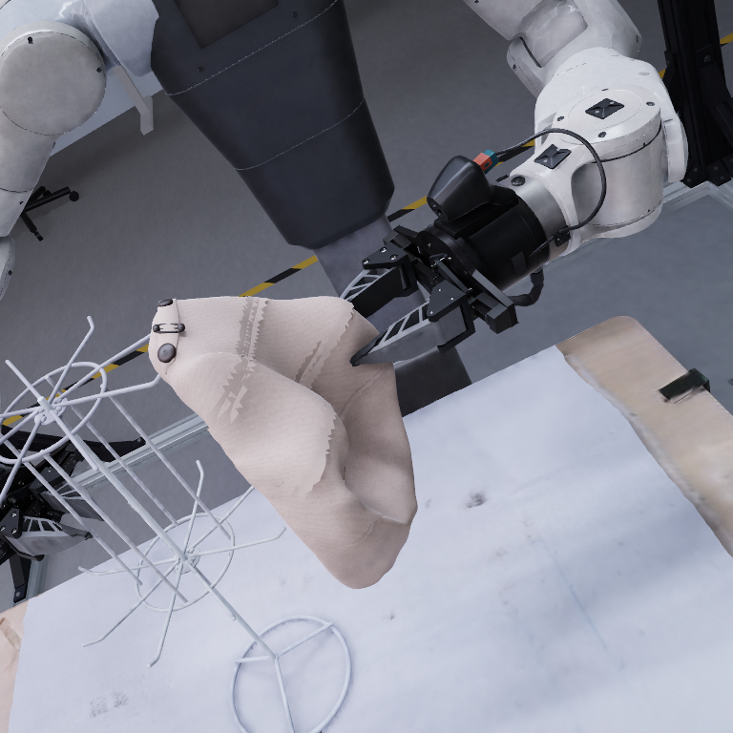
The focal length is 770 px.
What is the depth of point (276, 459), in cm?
47.0
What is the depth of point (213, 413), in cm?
47.2
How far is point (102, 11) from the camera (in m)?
0.750
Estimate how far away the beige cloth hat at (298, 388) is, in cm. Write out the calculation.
Real size ≈ 21.0 cm
Edge pixels: (222, 296), (410, 525)
Size in pixels = √((410 - 222)² + (525 - 296)²) = 296 px
Depth = focal length · real size / size in pixels = 770 · 21.0 / 296 = 54.6 cm
